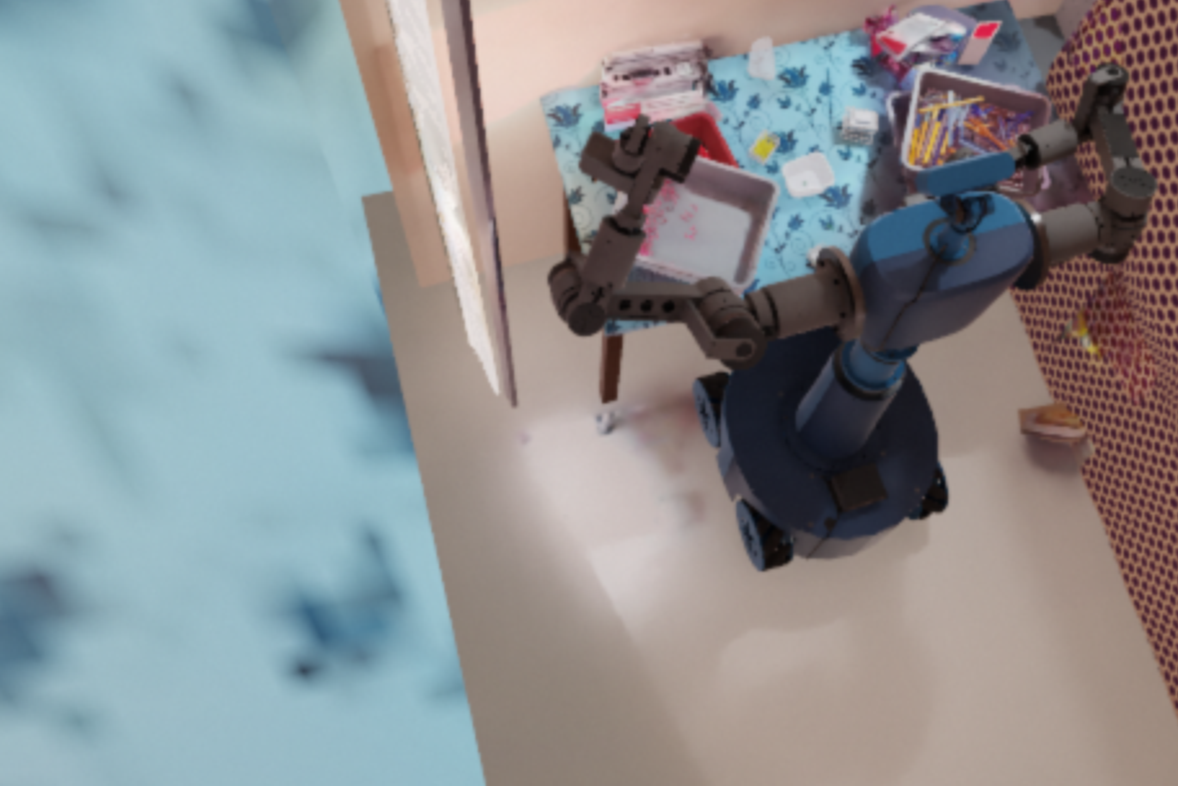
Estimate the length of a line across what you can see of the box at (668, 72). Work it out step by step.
Physical size ≈ 21.3 cm
Edges: (609, 80), (707, 67)
Size in the image = √((707 − 609)² + (80 − 67)²) = 99 px
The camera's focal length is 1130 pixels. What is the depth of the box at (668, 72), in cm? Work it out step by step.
Depth = focal length × physical size / size in the image = 1130 × 21.3 / 99 = 243.1 cm
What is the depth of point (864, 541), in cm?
273.4
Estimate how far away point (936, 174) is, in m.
1.750
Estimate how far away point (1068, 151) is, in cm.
217.7
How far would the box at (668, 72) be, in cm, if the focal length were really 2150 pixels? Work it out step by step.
Depth = focal length × physical size / size in the image = 2150 × 21.3 / 99 = 462.6 cm
